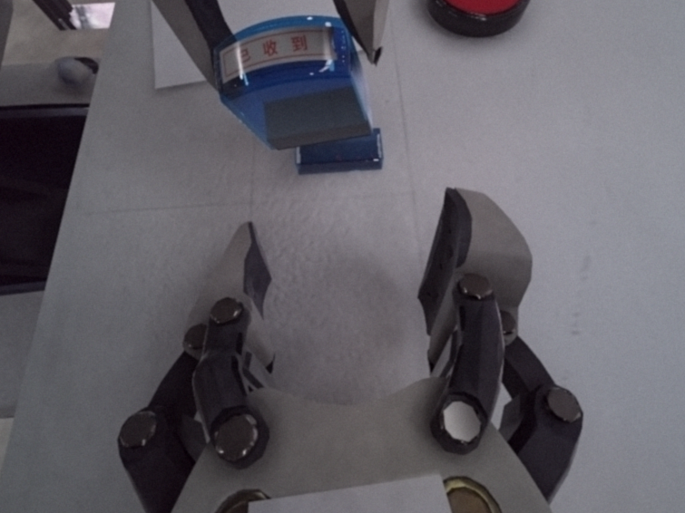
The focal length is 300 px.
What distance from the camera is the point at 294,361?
145 millimetres

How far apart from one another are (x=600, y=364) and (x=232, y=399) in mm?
164

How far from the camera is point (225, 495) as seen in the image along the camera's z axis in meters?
0.055

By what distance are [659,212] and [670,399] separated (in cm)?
9.7

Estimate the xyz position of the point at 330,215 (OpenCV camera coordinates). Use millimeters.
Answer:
(-6, -23, 169)

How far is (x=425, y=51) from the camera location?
20.4 centimetres

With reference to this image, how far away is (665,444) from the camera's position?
0.404 feet

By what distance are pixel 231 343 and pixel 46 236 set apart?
2.145 ft

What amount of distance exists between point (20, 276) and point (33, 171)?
242 millimetres

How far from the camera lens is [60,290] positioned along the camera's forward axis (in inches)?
6.45

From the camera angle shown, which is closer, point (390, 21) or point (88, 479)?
point (88, 479)

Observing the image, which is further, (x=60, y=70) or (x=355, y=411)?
(x=60, y=70)

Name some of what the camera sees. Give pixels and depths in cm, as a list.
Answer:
- blue plastic stamp [312, 59]: 9.2 cm

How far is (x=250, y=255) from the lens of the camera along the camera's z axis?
4.13 inches

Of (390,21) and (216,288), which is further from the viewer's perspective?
(390,21)

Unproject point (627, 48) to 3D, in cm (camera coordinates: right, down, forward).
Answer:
(18.8, -13.7, 19.6)

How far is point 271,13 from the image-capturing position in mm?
220

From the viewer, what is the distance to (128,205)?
17.8cm
